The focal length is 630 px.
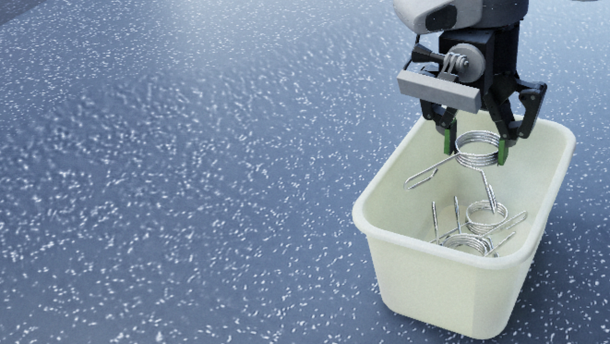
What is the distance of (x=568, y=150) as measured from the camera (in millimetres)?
728

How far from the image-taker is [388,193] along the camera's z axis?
753mm

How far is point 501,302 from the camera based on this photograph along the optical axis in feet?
2.157

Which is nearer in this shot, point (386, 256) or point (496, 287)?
point (496, 287)

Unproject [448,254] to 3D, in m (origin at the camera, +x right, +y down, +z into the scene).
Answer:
(0.143, 0.082, 0.619)

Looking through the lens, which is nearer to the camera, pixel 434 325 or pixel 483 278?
pixel 483 278

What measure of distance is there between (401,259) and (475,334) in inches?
5.02

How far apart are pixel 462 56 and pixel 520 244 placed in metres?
0.339

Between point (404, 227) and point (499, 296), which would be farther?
point (404, 227)

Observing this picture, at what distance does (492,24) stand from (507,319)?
329 mm

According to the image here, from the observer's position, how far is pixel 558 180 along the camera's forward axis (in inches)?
26.99

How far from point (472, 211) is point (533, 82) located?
0.267 metres

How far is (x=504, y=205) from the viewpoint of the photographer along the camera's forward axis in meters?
0.870

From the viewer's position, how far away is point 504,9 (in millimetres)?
583

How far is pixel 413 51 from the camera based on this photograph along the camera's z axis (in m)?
0.605

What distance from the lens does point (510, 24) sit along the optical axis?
2.024 ft

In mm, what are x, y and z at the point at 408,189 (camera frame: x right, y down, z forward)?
(115, 19, 696)
